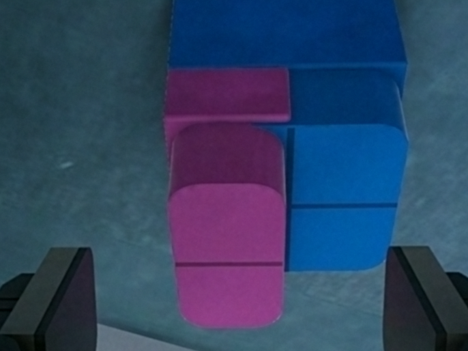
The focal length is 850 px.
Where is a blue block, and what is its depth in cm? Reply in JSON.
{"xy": [364, 127], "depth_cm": 20.6}
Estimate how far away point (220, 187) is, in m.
0.194
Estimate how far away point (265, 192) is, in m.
0.195
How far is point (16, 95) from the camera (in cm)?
27.7
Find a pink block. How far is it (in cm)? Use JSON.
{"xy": [232, 247], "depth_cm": 21.0}
